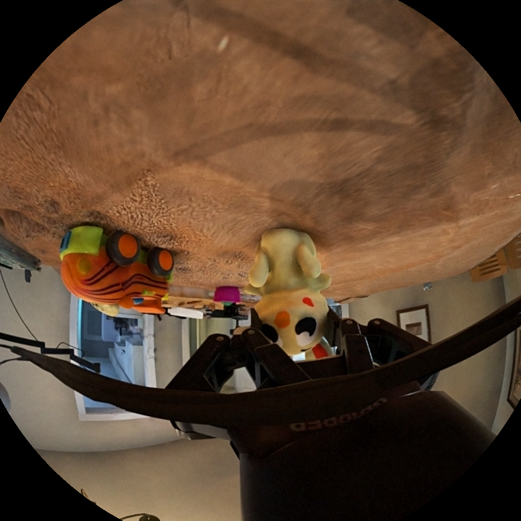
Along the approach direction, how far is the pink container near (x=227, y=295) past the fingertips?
220 millimeters

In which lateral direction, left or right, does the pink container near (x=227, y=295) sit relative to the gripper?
Left

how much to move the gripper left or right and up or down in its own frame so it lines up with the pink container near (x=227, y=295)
Left: 75 millimeters / down: 62 millimeters

